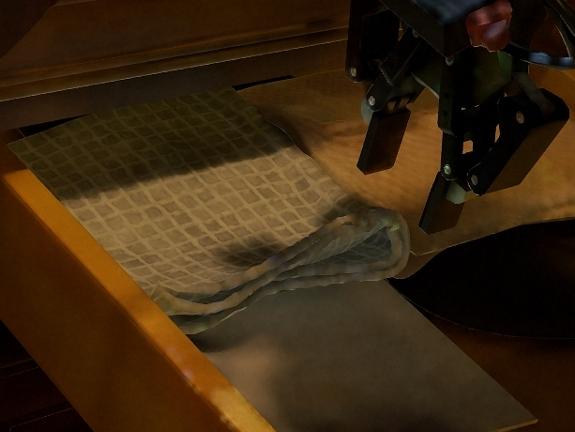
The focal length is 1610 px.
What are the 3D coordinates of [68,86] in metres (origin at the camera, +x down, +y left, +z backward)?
(-0.067, 0.114, -0.841)

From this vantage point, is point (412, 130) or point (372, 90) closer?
point (372, 90)

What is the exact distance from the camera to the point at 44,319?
0.853 meters

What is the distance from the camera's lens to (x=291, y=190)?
3.182 ft

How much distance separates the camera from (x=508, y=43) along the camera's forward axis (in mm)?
665

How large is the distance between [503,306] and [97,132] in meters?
0.263

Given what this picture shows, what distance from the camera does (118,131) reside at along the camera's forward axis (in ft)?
3.202

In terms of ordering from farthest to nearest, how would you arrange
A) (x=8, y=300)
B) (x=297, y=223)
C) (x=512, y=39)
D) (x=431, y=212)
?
(x=297, y=223)
(x=8, y=300)
(x=431, y=212)
(x=512, y=39)

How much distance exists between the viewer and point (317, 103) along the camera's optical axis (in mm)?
1054

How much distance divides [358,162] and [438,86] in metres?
0.080

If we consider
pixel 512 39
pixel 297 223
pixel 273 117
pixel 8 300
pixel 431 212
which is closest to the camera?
pixel 512 39

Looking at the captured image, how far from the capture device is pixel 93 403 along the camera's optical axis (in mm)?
829

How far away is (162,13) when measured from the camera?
2.798 ft

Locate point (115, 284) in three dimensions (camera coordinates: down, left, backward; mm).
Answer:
(34, 85, -800)

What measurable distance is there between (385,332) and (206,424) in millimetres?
185

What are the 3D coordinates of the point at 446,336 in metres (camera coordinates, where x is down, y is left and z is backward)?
(0.070, -0.092, -0.934)

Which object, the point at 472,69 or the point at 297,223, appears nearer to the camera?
the point at 472,69

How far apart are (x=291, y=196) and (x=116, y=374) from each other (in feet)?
0.669

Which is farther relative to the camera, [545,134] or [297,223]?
[297,223]

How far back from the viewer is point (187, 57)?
883mm

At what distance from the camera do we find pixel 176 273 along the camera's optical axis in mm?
875

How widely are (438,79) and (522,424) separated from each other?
0.194 m

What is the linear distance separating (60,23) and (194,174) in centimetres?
17.0
